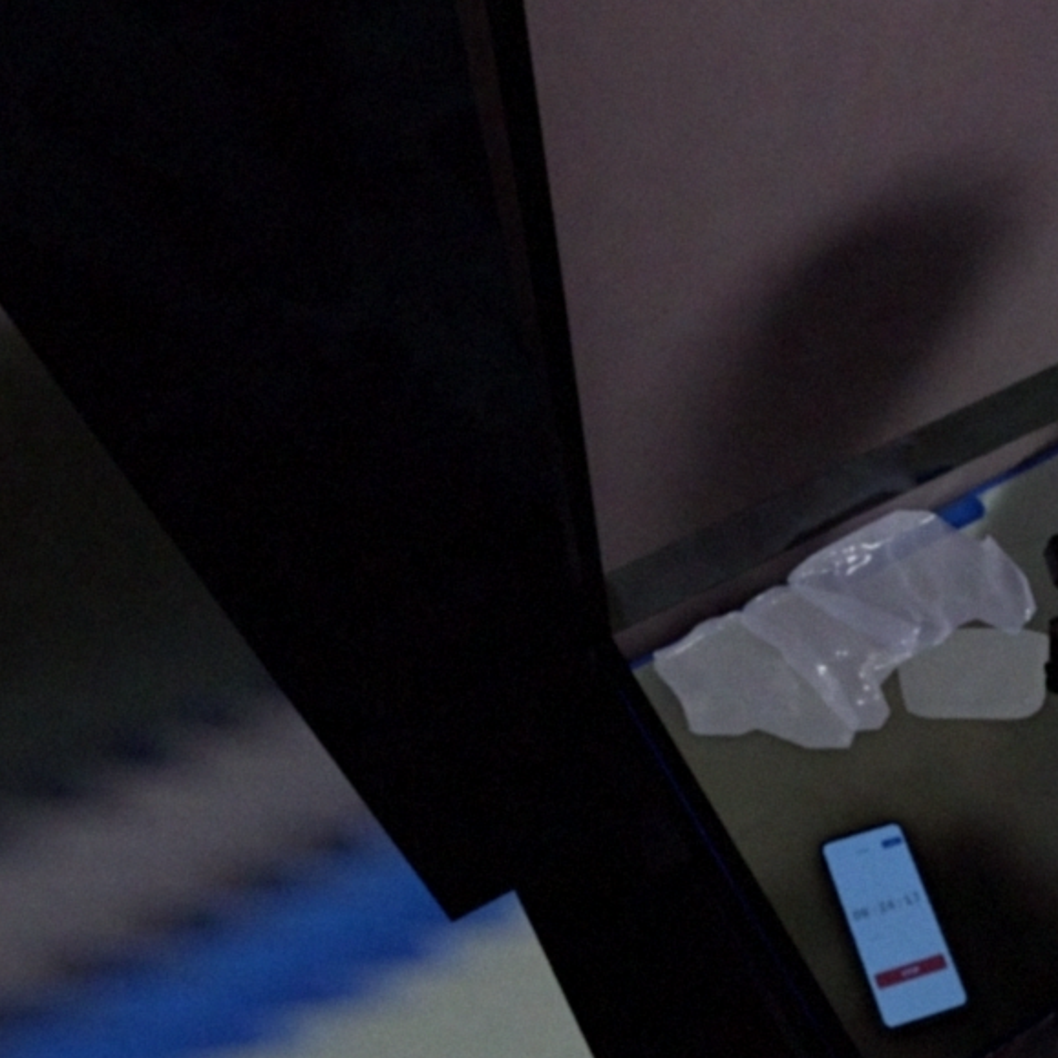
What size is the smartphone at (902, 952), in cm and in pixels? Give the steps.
True size ≈ 16.6 cm
Endpoints: (859, 829), (928, 1023)
Size in the image = √((928 - 859)² + (1023 - 829)²) = 206 px
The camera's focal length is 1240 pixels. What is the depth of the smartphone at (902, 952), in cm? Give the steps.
Distance = focal length · true size / size in the image = 1240 · 16.6 / 206 = 99.9 cm
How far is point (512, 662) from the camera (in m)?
1.279
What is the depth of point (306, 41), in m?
0.639
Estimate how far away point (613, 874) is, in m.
1.842
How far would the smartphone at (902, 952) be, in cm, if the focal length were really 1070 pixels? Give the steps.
Distance = focal length · true size / size in the image = 1070 · 16.6 / 206 = 86.2 cm
